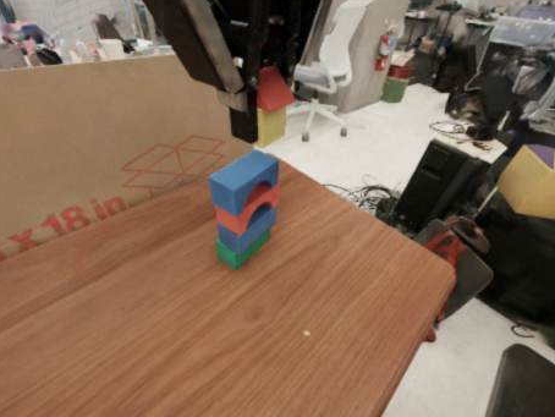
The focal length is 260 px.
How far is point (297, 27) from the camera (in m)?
0.162
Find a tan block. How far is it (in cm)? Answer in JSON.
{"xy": [531, 186], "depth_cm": 88.8}
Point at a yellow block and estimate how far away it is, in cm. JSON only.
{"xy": [268, 122], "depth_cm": 18.2}
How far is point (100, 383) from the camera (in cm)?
19.4
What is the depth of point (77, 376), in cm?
19.7
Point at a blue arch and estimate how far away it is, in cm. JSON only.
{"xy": [248, 169], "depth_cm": 22.0}
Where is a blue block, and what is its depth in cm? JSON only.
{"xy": [251, 235], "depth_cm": 25.8}
